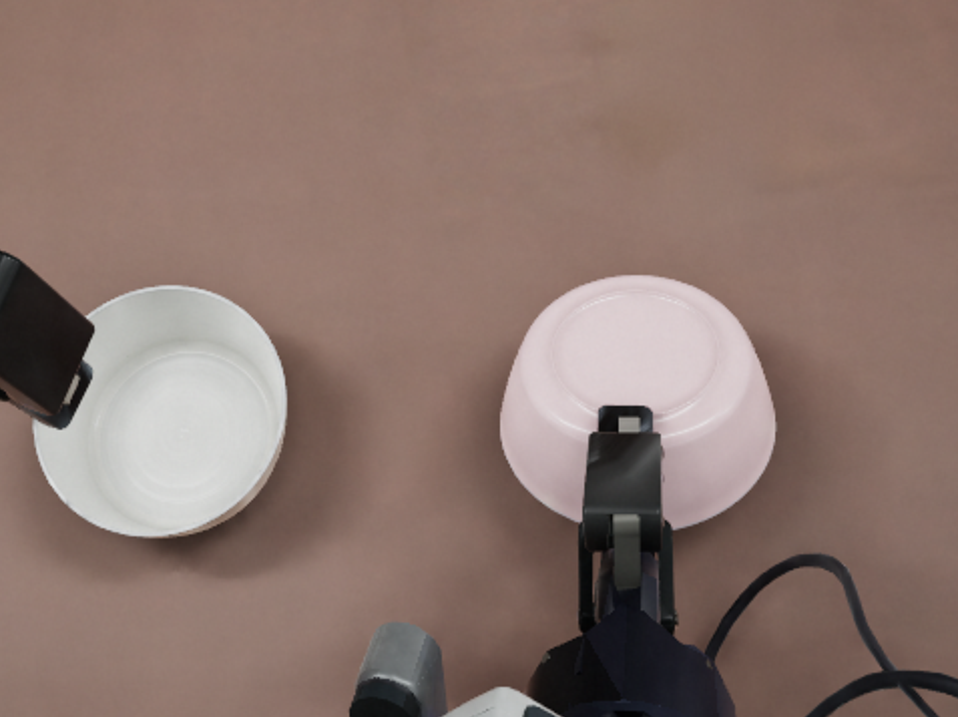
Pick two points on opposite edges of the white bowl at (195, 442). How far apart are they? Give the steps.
Physical size ≈ 11.9 cm
Edge pixels: (110, 531), (226, 299)
Size in pixels = √((226 - 110)² + (531 - 299)²) = 259 px
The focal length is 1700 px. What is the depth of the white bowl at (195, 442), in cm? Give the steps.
Distance = focal length × physical size / size in pixels = 1700 × 11.9 / 259 = 78.1 cm
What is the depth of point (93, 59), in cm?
90.4
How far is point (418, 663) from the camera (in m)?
0.570
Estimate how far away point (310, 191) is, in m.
0.851
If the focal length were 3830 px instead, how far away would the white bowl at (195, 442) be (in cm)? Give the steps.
Distance = focal length × physical size / size in pixels = 3830 × 11.9 / 259 = 176.0 cm
